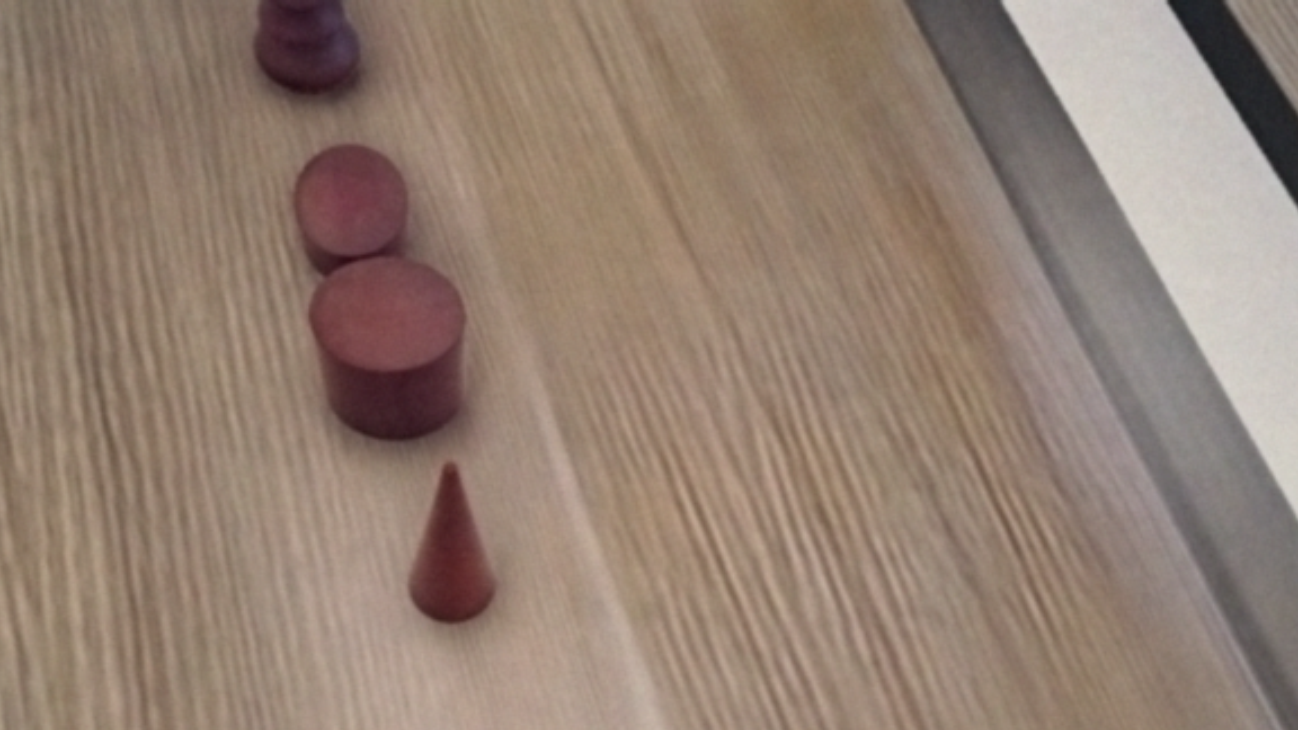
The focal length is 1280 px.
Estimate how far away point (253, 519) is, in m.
0.354
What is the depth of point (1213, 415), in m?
0.411
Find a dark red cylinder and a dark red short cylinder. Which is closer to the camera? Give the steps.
Dark red cylinder: pixel (397, 334), depth ≈ 34.0 cm
Dark red short cylinder: pixel (352, 206), depth ≈ 38.4 cm
Compare the depths: 34.0 < 38.4
Answer: dark red cylinder
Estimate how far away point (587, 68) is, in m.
0.443
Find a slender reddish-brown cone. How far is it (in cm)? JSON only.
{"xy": [451, 550], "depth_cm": 31.6}
